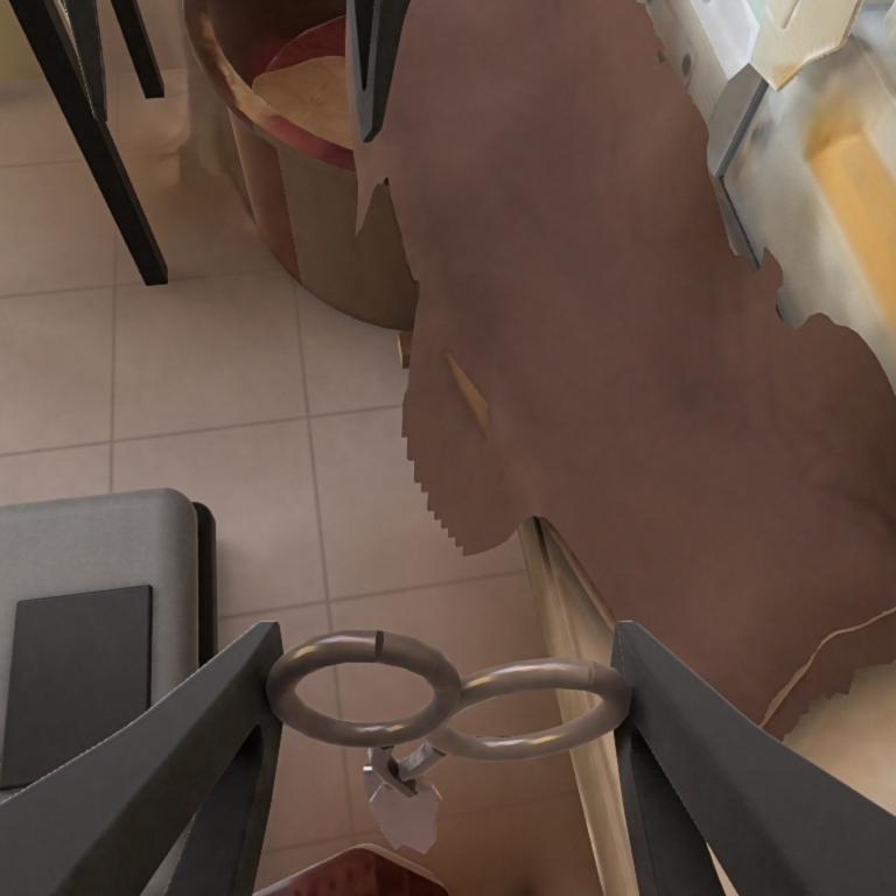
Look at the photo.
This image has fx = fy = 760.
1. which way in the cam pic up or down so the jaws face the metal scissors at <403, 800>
down
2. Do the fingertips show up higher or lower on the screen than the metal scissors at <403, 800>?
higher
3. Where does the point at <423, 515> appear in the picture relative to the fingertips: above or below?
above
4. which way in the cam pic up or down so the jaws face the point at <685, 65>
up
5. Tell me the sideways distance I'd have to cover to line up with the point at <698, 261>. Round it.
4 inches right
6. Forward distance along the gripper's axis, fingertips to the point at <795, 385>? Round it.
7 inches
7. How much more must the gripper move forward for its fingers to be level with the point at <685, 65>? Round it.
13 inches
